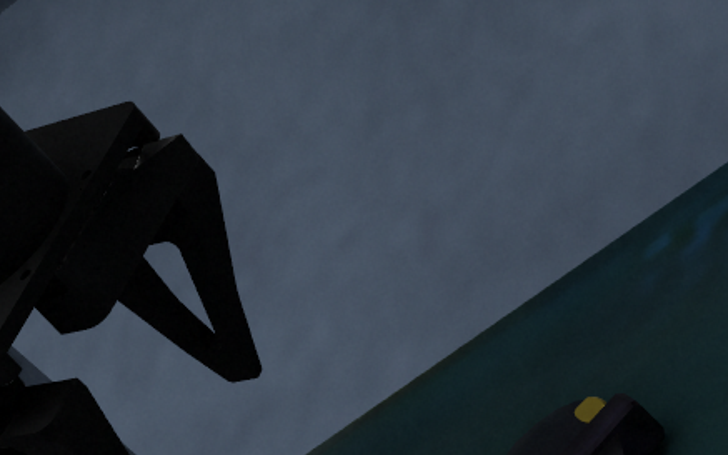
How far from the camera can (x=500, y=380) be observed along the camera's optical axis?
100.1cm

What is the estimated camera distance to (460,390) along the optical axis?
3.325ft

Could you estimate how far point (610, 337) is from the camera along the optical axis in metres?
0.974

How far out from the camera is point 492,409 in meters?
0.993

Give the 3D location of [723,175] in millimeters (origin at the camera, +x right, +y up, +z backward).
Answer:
(114, 16, -993)

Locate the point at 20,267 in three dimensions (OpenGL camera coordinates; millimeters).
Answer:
(-99, -11, -893)

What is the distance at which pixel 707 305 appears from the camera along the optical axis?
0.950 metres

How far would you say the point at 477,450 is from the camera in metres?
0.983

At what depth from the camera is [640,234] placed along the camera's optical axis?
1003 mm

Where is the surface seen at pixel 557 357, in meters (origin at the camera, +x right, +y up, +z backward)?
(0.061, -0.041, -0.987)

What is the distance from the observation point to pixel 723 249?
3.164ft

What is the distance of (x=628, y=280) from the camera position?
989 millimetres
